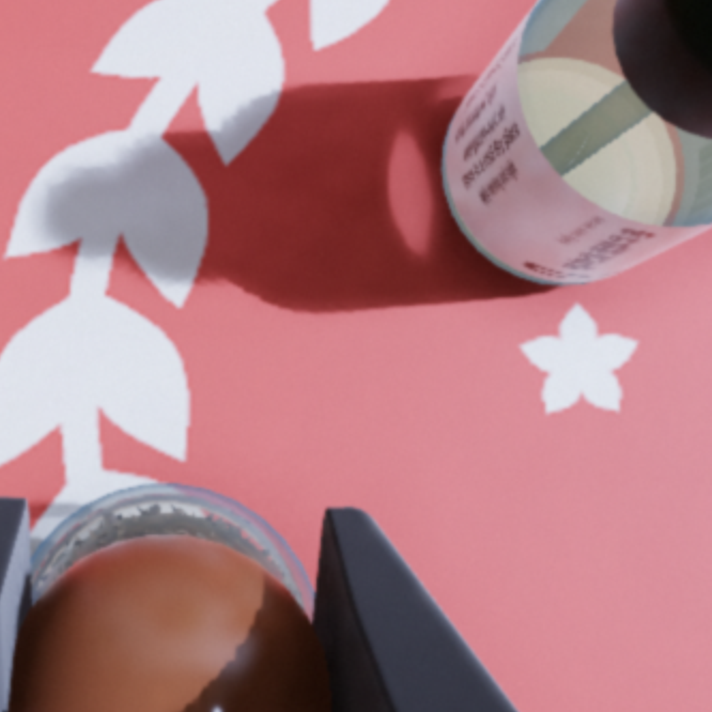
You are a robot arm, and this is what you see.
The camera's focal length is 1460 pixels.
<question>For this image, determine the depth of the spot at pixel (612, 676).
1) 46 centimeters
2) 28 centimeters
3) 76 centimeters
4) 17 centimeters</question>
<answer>4) 17 centimeters</answer>
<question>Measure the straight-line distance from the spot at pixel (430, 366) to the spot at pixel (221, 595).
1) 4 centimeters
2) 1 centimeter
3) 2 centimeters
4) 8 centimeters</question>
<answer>4) 8 centimeters</answer>
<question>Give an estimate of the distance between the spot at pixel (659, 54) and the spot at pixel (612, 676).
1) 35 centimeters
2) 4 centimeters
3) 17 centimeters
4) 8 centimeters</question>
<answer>4) 8 centimeters</answer>
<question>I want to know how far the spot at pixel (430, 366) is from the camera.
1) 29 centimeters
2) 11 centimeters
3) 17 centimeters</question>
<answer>3) 17 centimeters</answer>
